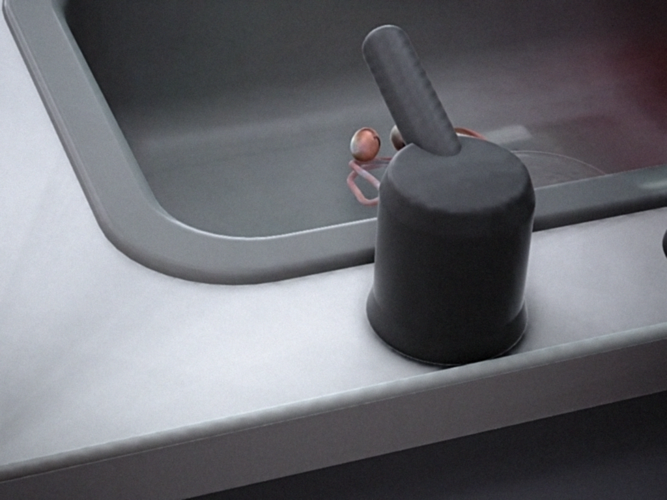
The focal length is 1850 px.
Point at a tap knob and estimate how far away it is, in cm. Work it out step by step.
Pixel: (459, 250)
Opposite edges: (378, 195), (534, 193)
Apparent size = sqrt((534 - 378)**2 + (195 - 193)**2) = 156 px
Real size ~ 3.5 cm
Distance = focal length * real size / apparent size = 1850 * 3.5 / 156 = 41.5 cm
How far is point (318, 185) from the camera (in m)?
0.600
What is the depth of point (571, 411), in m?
0.464
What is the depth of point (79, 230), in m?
0.469
